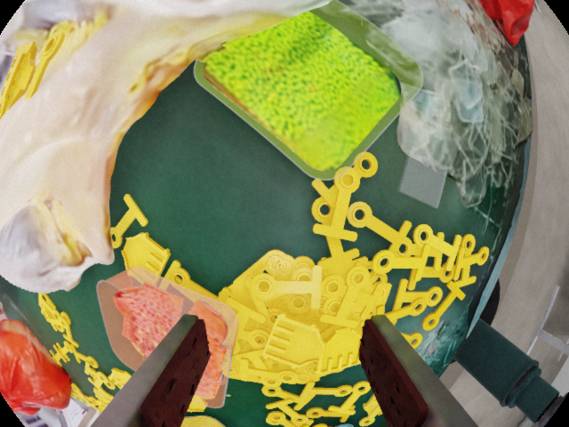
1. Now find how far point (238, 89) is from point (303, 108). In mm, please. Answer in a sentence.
The direct distance between point (303, 108) and point (238, 89) works out to 49 millimeters.
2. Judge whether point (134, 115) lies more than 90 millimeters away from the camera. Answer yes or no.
Yes
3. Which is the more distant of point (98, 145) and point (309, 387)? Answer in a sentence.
Of the two, point (98, 145) and point (309, 387), the farther is point (309, 387).
